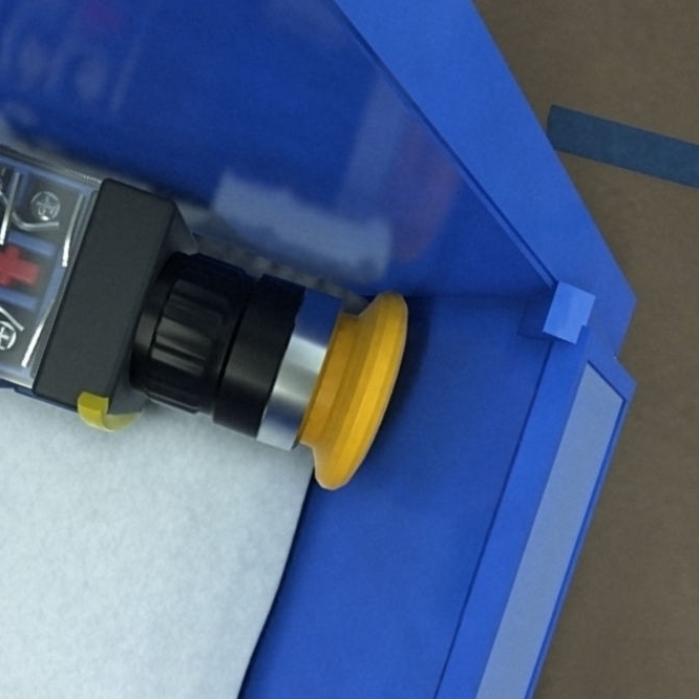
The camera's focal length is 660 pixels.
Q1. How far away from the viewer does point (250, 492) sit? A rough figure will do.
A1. 13 centimetres.

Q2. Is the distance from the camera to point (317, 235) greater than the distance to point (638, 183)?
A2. No.

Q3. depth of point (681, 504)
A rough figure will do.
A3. 18 centimetres.

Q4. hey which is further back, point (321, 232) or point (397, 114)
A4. Point (321, 232).

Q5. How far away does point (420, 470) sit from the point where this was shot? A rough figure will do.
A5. 12 centimetres.

